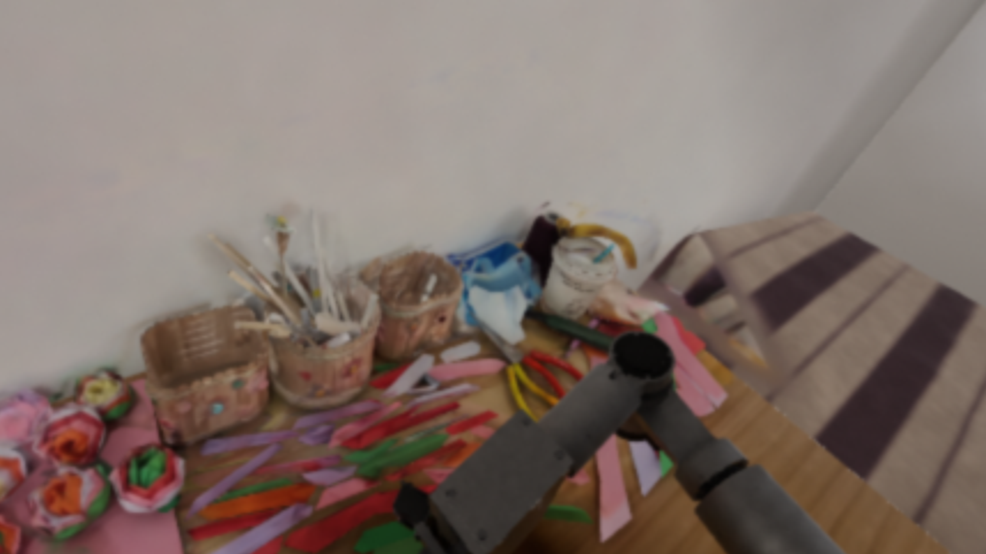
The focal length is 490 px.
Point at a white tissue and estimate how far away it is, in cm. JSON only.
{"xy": [504, 311], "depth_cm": 66.3}
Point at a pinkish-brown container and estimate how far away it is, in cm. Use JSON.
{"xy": [414, 334], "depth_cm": 57.9}
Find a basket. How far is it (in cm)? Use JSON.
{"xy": [228, 371], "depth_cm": 44.1}
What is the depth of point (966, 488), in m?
0.882
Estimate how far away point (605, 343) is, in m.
0.659
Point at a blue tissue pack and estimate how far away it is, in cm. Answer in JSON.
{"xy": [479, 272], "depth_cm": 69.4}
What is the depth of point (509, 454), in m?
0.288
